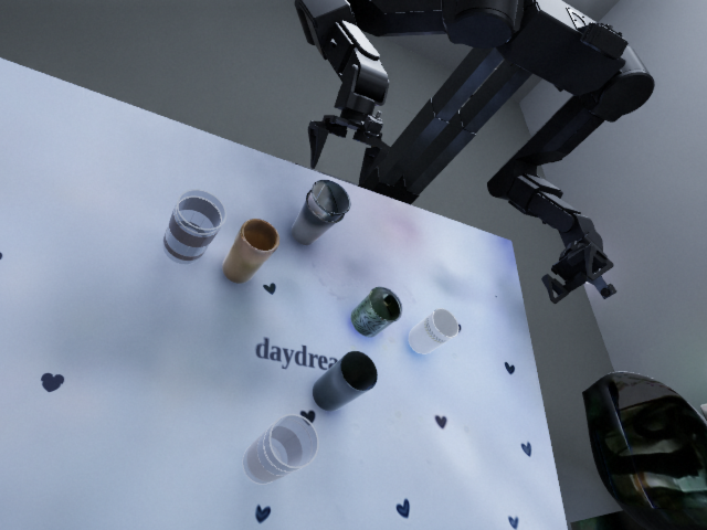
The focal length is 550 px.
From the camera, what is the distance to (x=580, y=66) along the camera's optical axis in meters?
1.16

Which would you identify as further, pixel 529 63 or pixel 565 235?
pixel 565 235

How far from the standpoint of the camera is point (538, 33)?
108.7 cm

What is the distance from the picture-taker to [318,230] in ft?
3.49

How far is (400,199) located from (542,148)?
1.495ft

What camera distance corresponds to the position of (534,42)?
110.3 cm

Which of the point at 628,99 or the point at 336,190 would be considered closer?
the point at 336,190

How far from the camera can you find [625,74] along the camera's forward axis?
118.5cm

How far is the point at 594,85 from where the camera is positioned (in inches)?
47.45

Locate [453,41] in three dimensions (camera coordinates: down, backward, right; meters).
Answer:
(-0.460, -1.126, 0.205)

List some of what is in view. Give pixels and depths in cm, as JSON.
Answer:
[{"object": "silver metal tumbler", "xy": [323, 199], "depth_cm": 109.0}, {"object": "green cup", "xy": [389, 305], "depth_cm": 107.9}, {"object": "clear plastic cup", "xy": [287, 441], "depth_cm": 82.8}, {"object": "tan cylindrical cup", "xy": [242, 258], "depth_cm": 92.5}, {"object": "dark gray cup", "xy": [328, 391], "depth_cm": 90.1}, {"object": "white cup", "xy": [422, 334], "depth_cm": 107.0}]

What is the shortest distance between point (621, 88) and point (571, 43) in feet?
0.62

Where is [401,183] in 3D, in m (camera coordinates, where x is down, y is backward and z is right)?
(-0.249, -1.678, 0.147)

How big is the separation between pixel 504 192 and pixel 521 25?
48.6cm

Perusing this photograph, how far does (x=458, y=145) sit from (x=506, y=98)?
179 mm

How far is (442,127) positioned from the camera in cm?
144.6

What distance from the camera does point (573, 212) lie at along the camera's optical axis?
1.33 meters

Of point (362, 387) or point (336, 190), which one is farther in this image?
point (336, 190)
